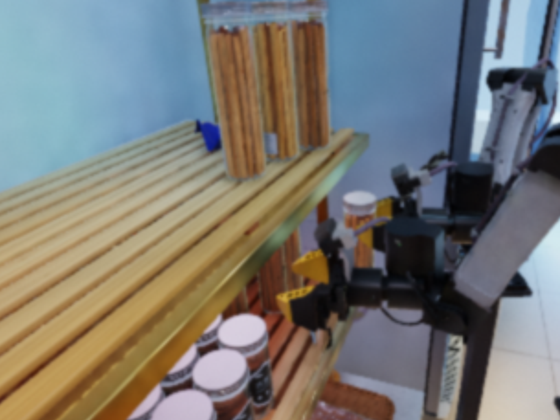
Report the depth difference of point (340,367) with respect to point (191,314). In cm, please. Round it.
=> 112
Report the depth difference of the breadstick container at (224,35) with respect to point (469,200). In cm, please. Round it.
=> -15
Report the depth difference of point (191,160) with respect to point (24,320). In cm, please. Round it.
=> 33
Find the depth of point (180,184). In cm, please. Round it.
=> 57
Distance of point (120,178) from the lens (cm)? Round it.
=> 59
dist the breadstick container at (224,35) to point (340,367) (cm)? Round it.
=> 127
